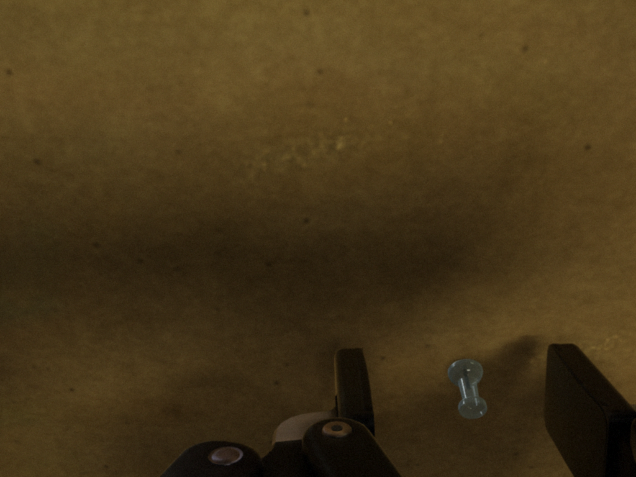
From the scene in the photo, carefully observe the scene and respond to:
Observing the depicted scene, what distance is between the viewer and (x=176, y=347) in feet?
0.588

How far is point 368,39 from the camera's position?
0.128 m

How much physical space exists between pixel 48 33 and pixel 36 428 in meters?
0.122

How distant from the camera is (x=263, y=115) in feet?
0.452

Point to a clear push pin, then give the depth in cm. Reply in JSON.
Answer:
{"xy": [467, 409], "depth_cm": 17.2}

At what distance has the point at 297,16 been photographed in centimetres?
12.6

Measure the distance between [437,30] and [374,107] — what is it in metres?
0.019

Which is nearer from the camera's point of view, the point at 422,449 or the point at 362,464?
the point at 362,464

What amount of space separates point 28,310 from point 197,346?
0.138ft

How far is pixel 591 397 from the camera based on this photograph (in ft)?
0.442

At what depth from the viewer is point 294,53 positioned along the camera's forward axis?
0.426ft

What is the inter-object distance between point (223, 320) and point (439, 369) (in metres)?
0.058

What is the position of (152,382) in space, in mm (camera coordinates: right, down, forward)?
(-44, 39, 188)

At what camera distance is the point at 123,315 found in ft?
0.565

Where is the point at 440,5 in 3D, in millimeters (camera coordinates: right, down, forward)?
(22, -41, 124)

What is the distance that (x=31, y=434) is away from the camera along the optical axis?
202 millimetres

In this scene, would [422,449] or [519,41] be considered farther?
[422,449]
